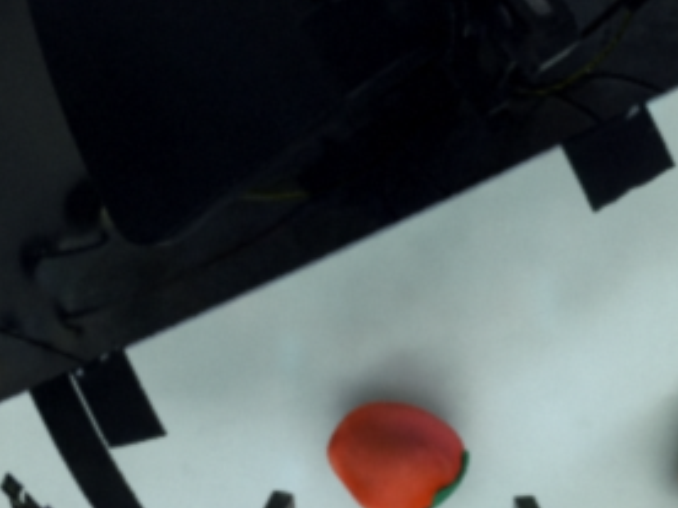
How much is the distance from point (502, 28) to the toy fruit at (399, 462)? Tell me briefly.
Roughly 16.3 centimetres in a straight line.

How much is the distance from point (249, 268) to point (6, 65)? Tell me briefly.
Roughly 110.2 centimetres in a straight line.

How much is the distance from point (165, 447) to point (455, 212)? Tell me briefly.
Roughly 19.7 centimetres in a straight line.

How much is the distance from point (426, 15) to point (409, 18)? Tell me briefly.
Roughly 0.8 centimetres in a straight line.

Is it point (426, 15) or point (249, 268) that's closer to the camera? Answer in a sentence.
Point (426, 15) is in front.

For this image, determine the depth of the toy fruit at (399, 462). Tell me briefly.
Somewhere near 15.8 centimetres.

